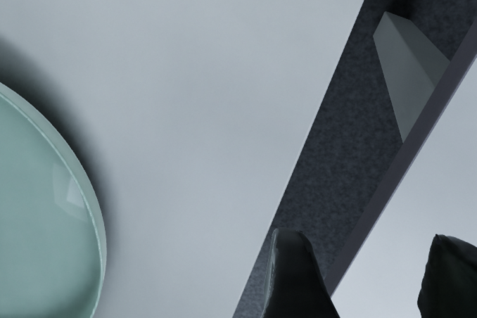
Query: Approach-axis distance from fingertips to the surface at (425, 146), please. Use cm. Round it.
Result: Close to 7 cm.
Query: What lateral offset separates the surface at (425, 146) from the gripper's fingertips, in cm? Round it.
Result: Looks like 5 cm right.
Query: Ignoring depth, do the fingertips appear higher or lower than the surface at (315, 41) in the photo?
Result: The fingertips are lower in the photo.
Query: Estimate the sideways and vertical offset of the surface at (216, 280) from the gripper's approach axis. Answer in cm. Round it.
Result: Go 3 cm left and 8 cm down.
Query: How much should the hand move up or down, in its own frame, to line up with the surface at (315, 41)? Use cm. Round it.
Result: It's 4 cm up in the gripper's frame.
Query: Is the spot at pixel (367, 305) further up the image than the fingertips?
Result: No.
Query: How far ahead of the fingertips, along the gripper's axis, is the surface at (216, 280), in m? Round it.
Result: Something like 0.09 m.
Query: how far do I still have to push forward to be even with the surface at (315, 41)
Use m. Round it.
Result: Estimated 0.08 m.
